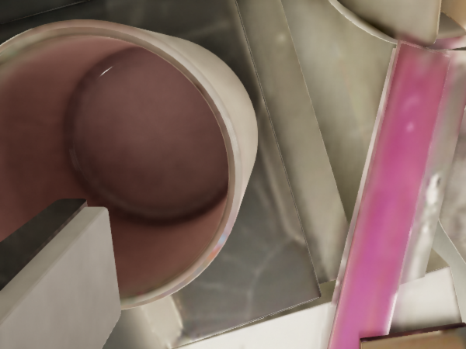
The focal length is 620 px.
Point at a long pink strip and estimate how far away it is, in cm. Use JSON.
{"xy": [373, 239], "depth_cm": 26.6}
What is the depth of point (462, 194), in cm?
29.1
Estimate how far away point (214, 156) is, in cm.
26.0
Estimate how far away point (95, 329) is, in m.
0.082
